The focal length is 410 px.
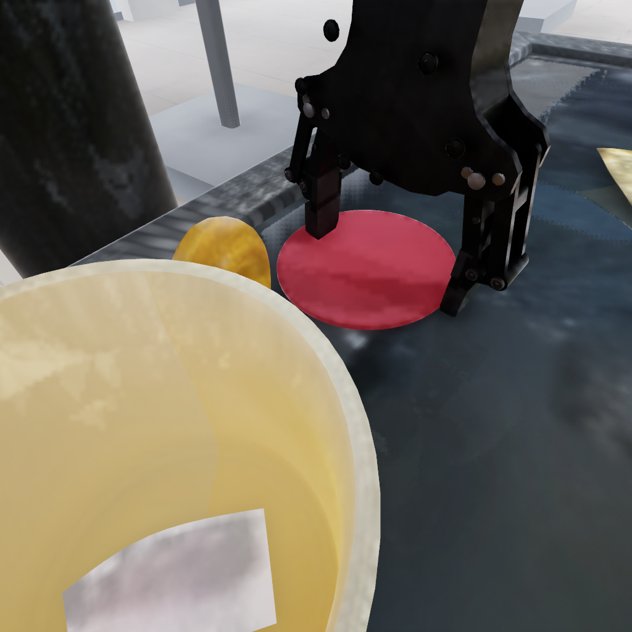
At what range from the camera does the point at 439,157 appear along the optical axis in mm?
134

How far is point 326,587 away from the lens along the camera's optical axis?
10.8 cm

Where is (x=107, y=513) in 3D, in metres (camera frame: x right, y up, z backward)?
(-0.064, -0.060, -0.125)

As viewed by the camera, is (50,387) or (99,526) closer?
(50,387)

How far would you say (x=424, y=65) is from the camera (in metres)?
0.116

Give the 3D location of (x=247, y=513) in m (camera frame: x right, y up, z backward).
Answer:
(-0.020, -0.058, -0.119)

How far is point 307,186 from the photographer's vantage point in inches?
7.47

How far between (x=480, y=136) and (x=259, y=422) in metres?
0.106

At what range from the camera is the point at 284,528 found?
12.0 cm

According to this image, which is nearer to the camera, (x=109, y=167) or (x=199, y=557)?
(x=199, y=557)

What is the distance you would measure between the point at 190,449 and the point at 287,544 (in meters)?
0.043

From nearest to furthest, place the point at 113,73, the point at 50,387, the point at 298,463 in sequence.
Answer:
the point at 50,387
the point at 298,463
the point at 113,73

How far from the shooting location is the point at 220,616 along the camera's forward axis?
103 millimetres

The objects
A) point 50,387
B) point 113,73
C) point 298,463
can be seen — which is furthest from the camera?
point 113,73

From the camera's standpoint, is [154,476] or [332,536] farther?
[154,476]

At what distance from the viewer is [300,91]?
152 millimetres

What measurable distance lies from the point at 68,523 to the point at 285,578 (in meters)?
0.065

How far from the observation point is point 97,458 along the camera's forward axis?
0.390ft

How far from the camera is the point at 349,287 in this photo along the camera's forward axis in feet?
0.627

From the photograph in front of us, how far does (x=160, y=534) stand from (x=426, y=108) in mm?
150

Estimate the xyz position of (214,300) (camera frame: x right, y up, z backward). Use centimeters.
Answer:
(-2.1, 0.3, -8.5)

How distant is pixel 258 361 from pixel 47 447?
6.2 cm
